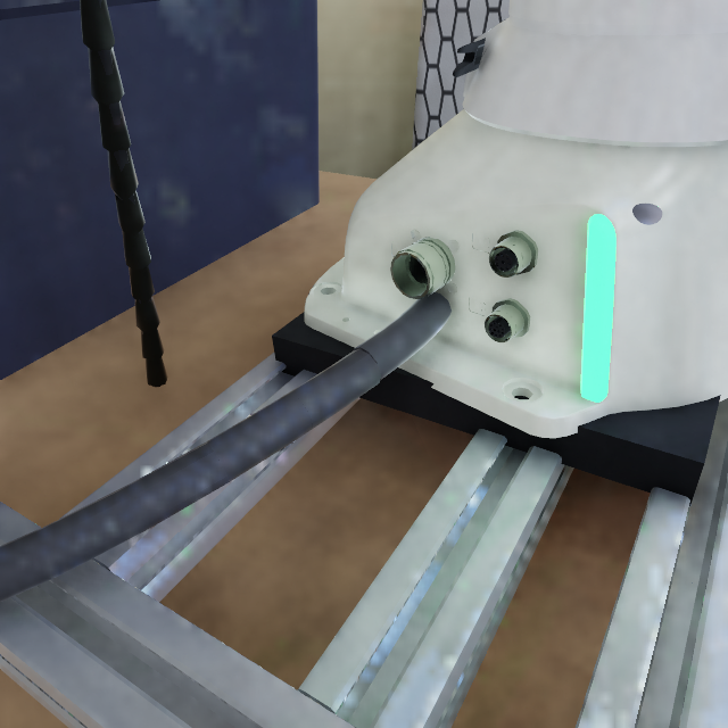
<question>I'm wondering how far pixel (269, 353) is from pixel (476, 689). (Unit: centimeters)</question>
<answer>24.5 centimeters</answer>
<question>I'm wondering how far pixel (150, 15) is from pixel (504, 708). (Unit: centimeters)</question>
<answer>43.4 centimeters</answer>
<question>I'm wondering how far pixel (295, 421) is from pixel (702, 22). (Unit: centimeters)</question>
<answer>18.4 centimeters</answer>
